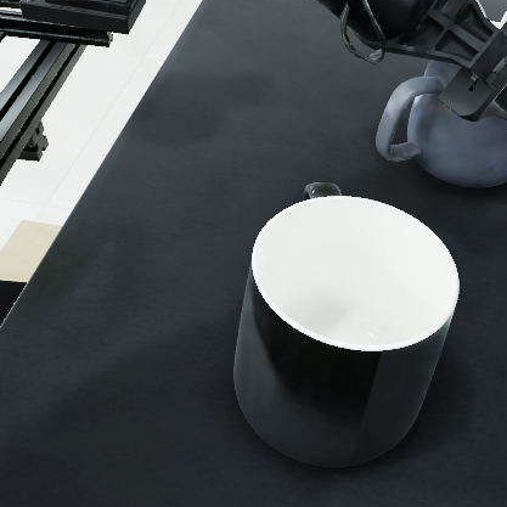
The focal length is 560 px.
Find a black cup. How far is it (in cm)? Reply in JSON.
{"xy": [343, 320], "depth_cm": 30.3}
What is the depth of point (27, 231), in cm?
134.6
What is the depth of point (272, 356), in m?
0.212
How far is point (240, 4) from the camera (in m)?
0.569
